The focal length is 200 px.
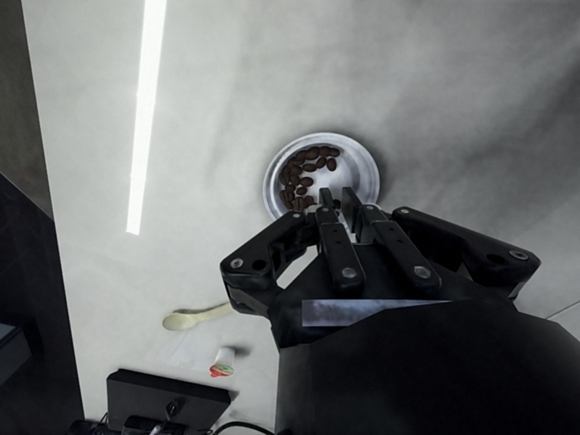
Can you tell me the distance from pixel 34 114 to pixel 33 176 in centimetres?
36.8

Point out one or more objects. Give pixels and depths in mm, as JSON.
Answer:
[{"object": "pale yellow spoon", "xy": [179, 319], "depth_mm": 285}, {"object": "small creamer pod", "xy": [221, 361], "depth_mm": 302}]

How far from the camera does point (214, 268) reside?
0.769 feet

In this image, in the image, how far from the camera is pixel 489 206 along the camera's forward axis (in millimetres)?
186

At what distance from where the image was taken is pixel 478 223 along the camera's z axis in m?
0.196

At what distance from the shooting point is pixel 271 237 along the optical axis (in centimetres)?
10.0

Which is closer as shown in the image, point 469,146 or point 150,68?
point 150,68

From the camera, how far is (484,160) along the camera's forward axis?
165mm

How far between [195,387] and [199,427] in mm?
187

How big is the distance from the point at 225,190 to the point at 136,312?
0.802 ft

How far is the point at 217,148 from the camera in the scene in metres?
0.164

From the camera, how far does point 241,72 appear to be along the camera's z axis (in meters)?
0.138

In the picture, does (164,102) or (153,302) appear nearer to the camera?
(164,102)

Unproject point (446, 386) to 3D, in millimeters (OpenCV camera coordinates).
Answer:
(23, 25, 29)

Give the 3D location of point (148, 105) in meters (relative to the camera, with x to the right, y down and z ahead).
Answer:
(-0.105, -0.084, 0.149)

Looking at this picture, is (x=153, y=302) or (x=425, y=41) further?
(x=153, y=302)

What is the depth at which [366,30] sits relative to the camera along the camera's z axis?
12.6 cm

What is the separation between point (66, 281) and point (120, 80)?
0.263 m
